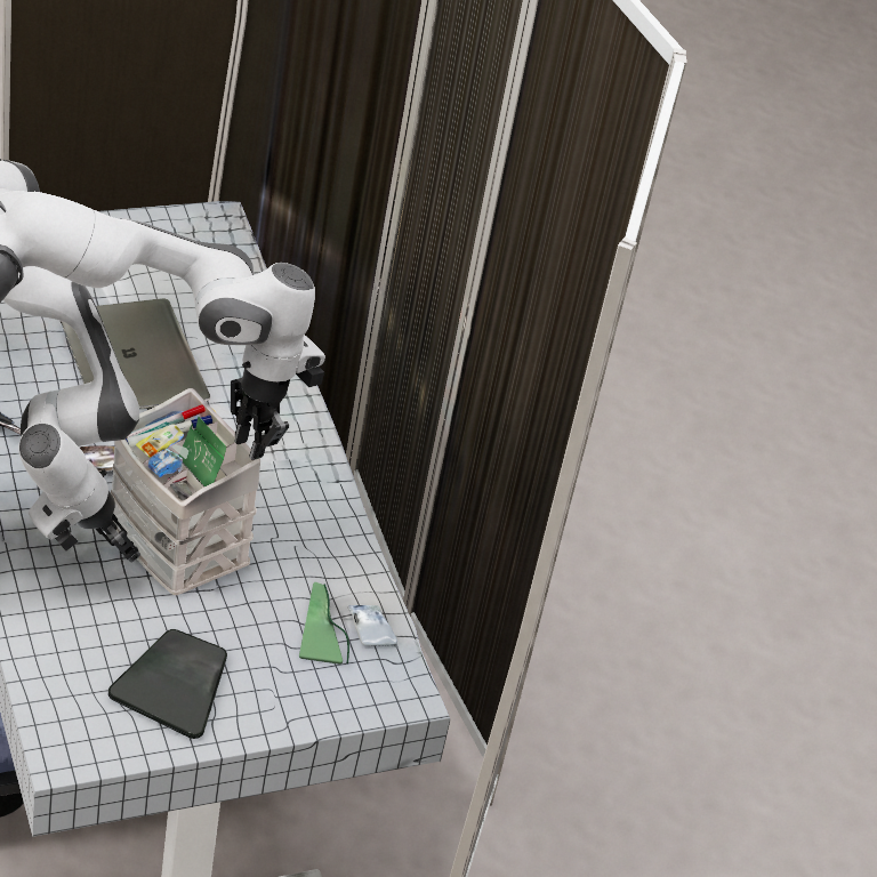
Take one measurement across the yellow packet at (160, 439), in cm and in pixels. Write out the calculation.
Real size ≈ 7.2 cm
Opposite edges: (142, 450), (180, 429)
Apparent size = √((180 - 142)² + (450 - 429)²) = 43 px
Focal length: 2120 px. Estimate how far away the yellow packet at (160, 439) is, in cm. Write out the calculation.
Depth = focal length · real size / apparent size = 2120 · 7.2 / 43 = 355.0 cm
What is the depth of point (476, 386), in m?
4.02
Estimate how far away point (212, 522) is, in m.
3.52
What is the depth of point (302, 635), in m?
3.54
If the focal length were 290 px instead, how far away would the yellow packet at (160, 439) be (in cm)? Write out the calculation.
Depth = focal length · real size / apparent size = 290 · 7.2 / 43 = 48.6 cm
